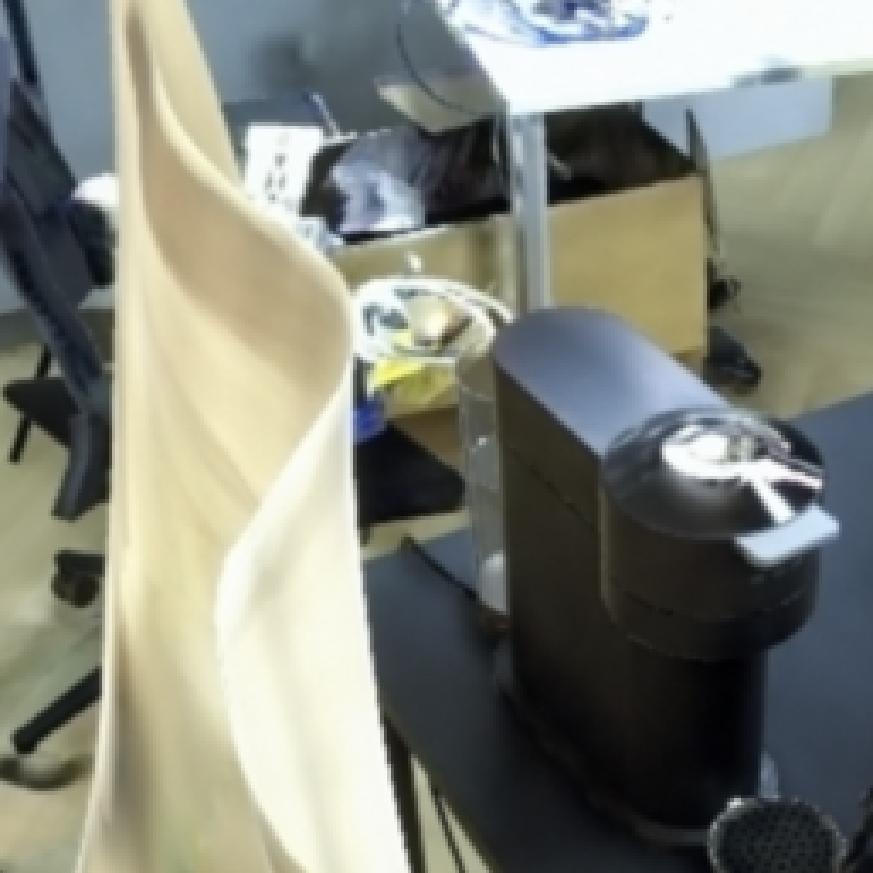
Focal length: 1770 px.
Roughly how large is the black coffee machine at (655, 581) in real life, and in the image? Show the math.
True span ≈ 33.8 cm
Endpoints: (642, 845), (668, 353)
Apparent span = √((668 − 642)² + (845 − 353)²) = 493 px
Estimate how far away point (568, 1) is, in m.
2.434
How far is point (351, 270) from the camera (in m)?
2.465
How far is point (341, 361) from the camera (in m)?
0.890
